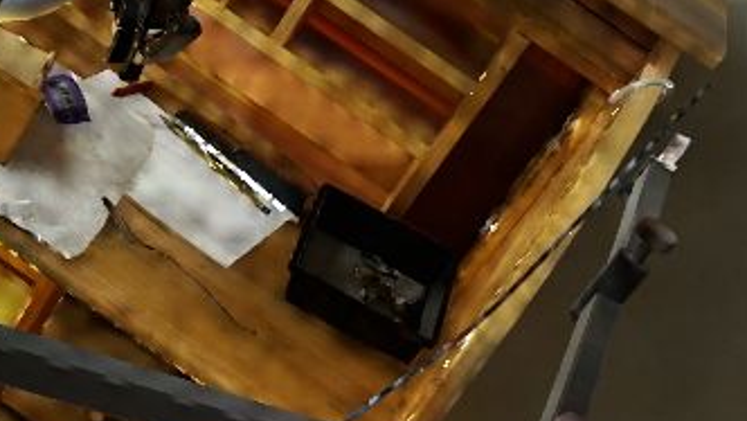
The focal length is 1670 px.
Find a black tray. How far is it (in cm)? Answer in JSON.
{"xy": [345, 219], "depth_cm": 183.5}
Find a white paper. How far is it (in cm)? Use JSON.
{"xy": [167, 181], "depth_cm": 180.5}
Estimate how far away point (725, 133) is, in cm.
194.1
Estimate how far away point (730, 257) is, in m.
2.00
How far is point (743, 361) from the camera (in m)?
2.05
